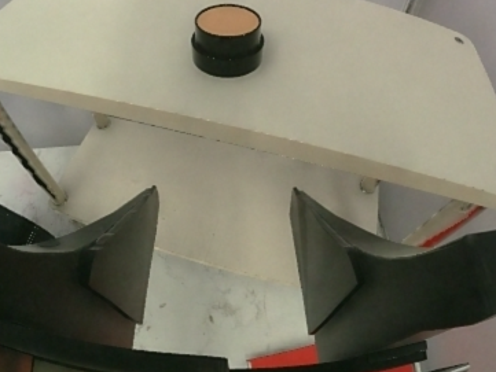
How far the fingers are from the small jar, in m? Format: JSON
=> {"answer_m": 0.082}
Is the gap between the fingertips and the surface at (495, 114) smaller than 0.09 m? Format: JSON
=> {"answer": false}
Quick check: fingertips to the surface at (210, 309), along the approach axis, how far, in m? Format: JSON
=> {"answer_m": 0.020}
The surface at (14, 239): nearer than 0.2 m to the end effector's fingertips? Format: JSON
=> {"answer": false}
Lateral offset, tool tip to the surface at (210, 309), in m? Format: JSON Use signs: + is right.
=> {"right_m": -0.031}
